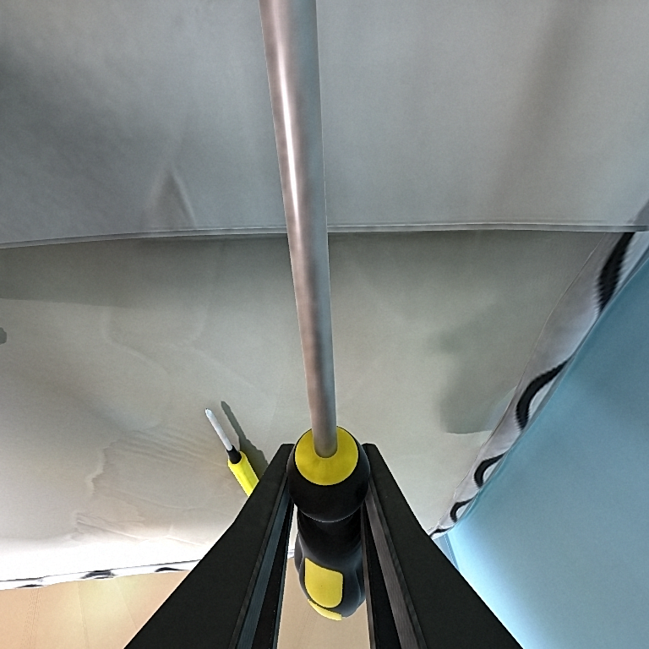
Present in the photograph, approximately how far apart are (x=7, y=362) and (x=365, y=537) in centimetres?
22.5

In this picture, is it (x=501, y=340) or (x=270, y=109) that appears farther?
(x=501, y=340)

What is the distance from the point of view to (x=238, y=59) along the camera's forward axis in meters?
0.08

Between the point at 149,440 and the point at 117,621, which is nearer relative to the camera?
the point at 149,440

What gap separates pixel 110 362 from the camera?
169 mm

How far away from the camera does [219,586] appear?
4.6 centimetres

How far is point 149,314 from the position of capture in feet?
0.48

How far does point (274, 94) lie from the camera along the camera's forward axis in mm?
33

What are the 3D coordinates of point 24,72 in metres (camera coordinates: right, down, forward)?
(-0.094, -0.079, 0.085)

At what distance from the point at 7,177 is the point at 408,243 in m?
0.16

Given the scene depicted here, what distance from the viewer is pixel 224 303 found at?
0.466 feet

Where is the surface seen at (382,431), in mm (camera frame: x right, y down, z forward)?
(46, 85, 215)

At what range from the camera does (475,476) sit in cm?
26.0

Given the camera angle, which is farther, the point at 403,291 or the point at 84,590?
the point at 84,590

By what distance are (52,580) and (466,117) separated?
735mm

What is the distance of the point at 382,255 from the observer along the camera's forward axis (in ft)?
0.40

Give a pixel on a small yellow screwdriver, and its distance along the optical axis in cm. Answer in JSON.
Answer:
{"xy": [237, 466], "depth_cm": 22.1}

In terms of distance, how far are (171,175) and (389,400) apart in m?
0.17
